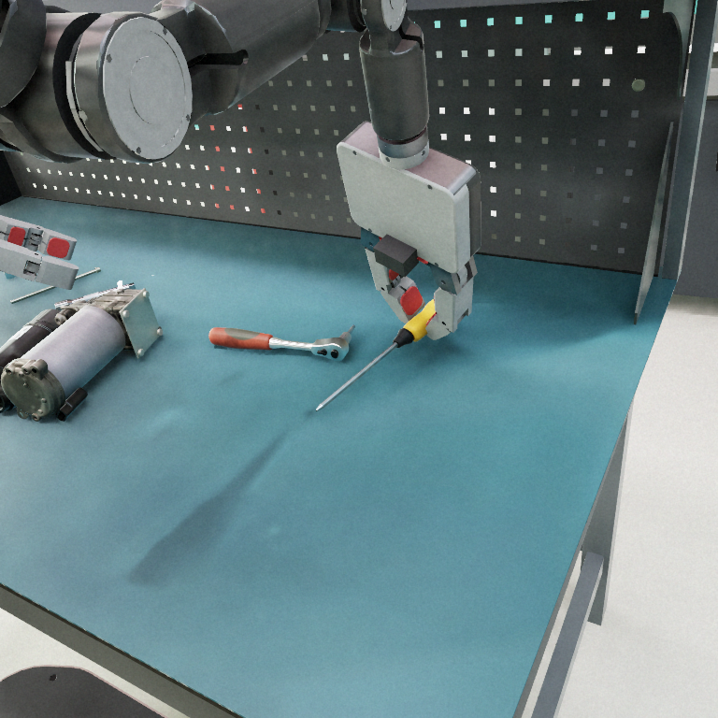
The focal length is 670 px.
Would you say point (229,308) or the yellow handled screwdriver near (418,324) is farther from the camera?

I think point (229,308).

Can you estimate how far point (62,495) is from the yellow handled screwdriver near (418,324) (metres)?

The distance is about 0.442 m.

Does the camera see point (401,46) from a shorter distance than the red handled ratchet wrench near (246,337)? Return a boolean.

True

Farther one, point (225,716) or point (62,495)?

Point (62,495) sits farther back.

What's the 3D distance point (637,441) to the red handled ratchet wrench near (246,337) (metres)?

About 1.270 m apart.

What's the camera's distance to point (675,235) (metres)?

Looks like 0.886 m.

